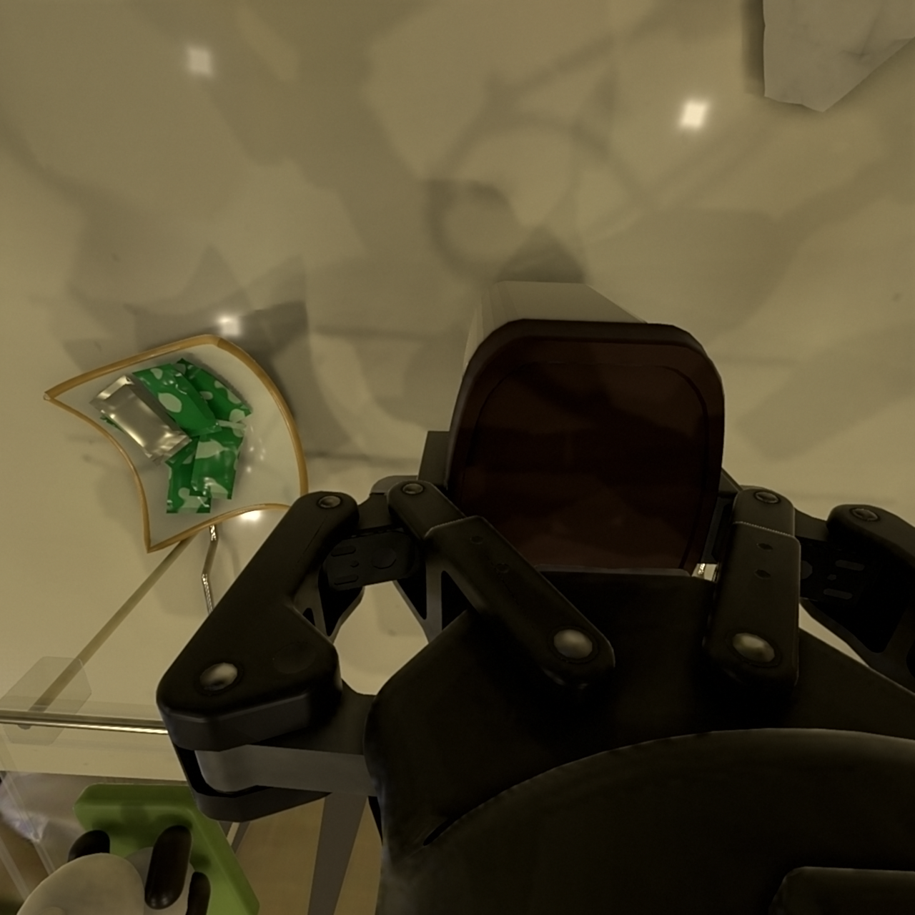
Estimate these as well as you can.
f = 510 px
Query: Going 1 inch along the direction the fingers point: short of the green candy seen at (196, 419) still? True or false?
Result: True.
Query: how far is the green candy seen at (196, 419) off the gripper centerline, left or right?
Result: 6.0 inches left.
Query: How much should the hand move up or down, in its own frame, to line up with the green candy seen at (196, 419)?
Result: 0.5 inches down.
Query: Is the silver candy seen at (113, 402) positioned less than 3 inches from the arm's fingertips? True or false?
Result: False.
